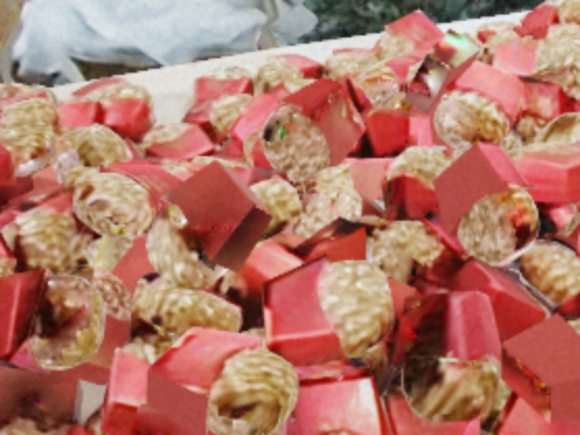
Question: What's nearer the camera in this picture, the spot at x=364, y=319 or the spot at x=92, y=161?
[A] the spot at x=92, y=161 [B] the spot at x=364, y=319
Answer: B

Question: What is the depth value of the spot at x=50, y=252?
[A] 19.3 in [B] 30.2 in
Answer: B

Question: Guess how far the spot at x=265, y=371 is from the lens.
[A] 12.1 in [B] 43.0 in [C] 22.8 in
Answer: C

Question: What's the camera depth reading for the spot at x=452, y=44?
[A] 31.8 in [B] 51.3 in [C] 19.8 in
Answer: A

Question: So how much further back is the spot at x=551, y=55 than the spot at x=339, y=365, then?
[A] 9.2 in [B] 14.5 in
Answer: A

